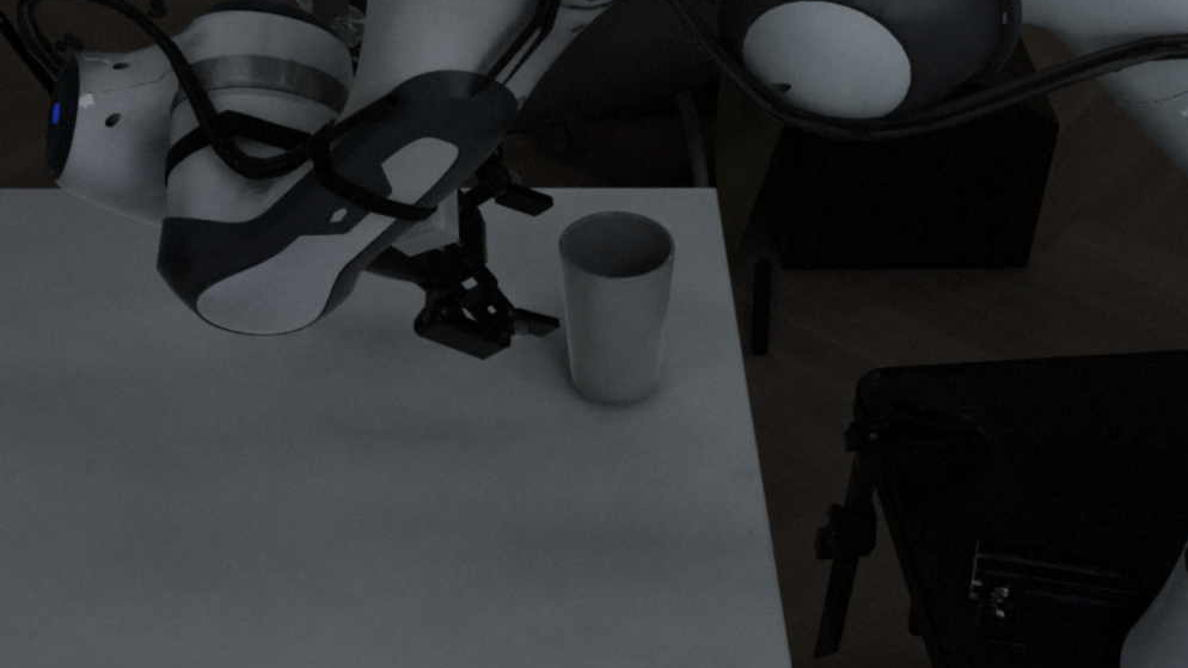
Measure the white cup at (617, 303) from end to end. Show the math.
Physical span ~ 14.5 cm
Edges: (617, 211), (617, 402)
Apparent span = 402 - 211 = 191 px
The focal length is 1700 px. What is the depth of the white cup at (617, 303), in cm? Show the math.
Depth = focal length * physical span / apparent span = 1700 * 14.5 / 191 = 129.1 cm
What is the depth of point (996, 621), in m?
1.124
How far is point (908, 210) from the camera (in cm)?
259.4
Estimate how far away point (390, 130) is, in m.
0.779
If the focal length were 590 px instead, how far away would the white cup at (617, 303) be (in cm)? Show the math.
Depth = focal length * physical span / apparent span = 590 * 14.5 / 191 = 44.8 cm
